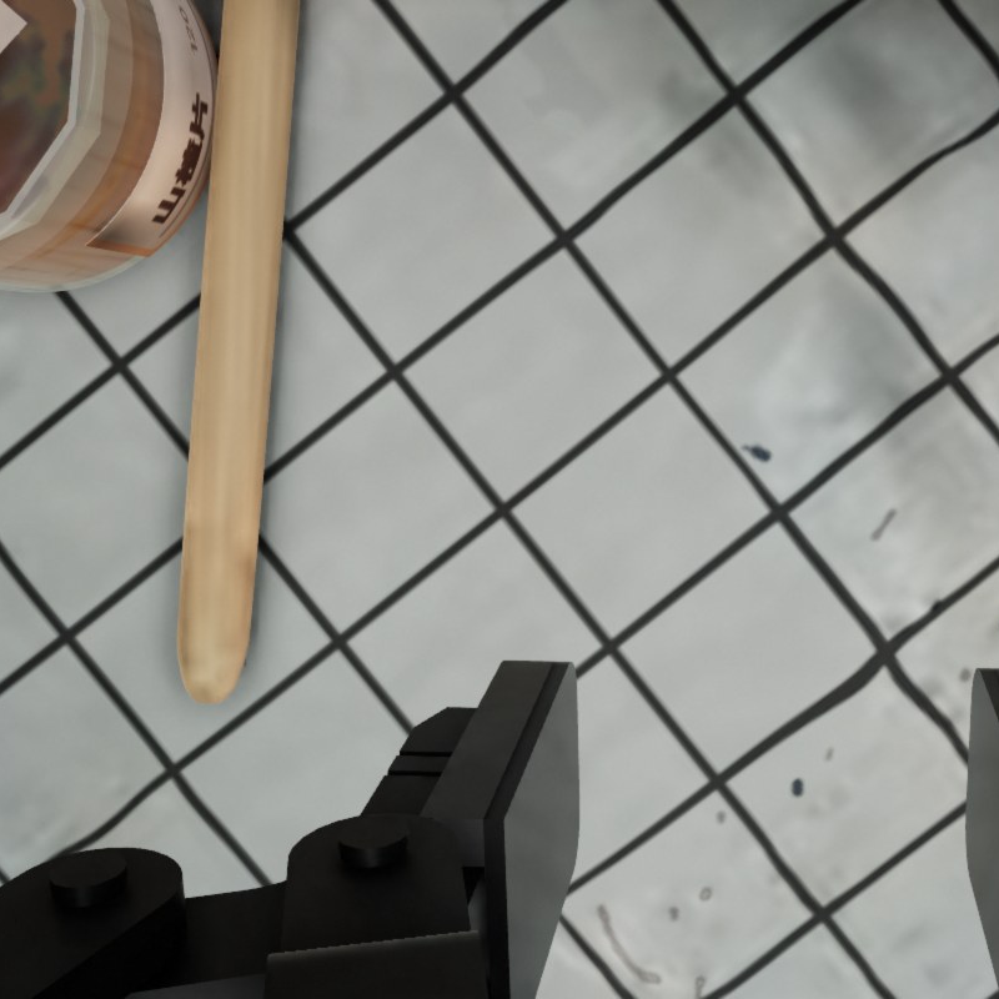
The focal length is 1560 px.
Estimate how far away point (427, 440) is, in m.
0.341
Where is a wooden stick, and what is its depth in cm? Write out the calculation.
Location: (254, 109)
Endpoints: (197, 347), (273, 353)
Size in pixels = √((273 − 197)² + (353 − 347)²) = 76 px
Real size ≈ 1.5 cm
Distance = focal length × real size / size in pixels = 1560 × 1.5 / 76 = 30.8 cm
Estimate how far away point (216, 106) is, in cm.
32.4
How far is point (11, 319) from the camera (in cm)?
34.1
